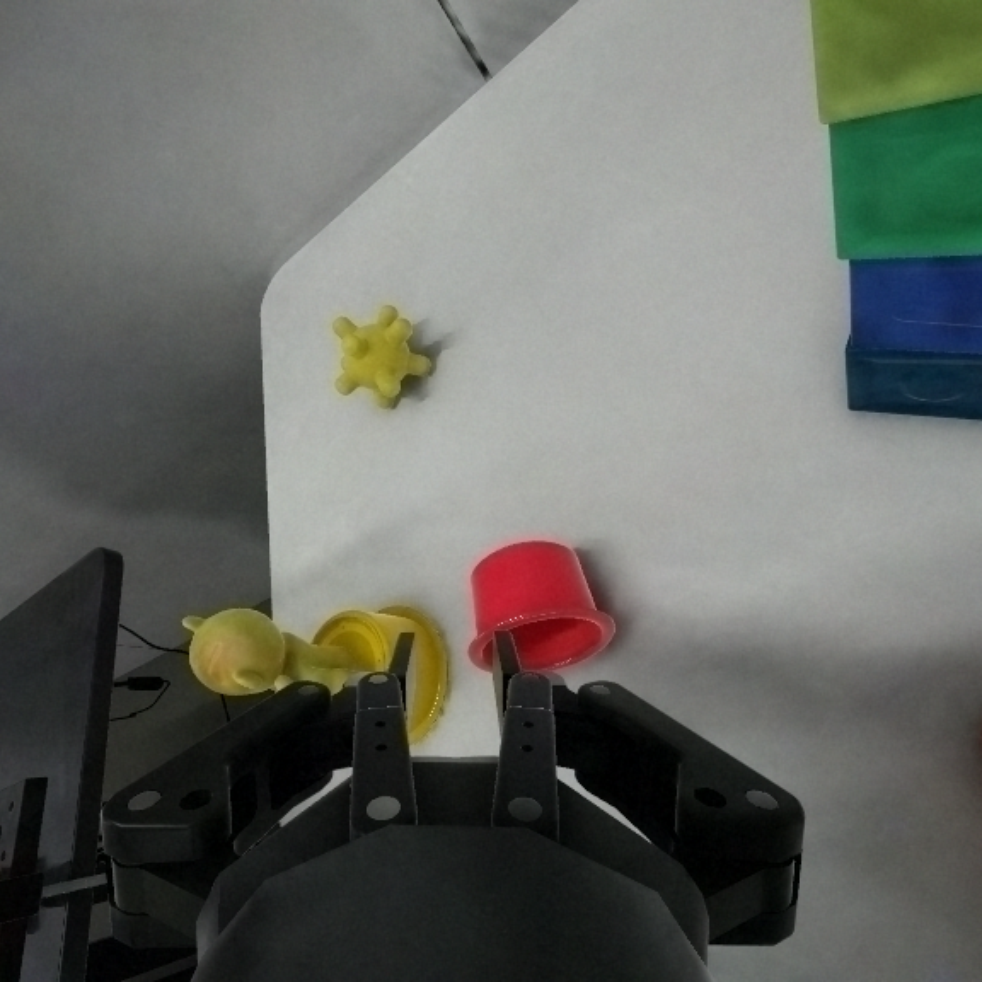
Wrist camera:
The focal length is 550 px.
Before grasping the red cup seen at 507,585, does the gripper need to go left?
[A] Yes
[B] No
B
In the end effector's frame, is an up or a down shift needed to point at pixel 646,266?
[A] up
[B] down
A
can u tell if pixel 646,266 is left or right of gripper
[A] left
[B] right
B
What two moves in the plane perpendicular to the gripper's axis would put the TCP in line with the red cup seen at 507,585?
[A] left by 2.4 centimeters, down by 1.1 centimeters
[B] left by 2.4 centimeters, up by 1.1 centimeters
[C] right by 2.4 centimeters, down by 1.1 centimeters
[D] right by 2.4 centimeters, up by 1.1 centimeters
D
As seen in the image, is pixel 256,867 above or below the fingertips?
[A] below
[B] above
A
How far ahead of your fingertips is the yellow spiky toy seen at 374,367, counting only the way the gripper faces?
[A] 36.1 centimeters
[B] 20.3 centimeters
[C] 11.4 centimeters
B
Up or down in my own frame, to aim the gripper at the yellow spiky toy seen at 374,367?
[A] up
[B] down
A
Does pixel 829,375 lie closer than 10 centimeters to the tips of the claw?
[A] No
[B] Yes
A
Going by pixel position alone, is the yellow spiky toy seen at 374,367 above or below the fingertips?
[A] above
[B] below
A
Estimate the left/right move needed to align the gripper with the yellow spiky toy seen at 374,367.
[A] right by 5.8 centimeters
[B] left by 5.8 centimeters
B
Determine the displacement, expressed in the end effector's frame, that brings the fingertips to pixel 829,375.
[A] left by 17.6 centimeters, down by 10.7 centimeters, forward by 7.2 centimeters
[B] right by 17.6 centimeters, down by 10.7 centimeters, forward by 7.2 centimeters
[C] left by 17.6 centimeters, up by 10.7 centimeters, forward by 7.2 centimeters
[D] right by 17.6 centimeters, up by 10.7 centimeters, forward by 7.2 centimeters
D
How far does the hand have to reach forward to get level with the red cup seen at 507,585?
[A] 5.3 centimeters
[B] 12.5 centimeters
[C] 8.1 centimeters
A
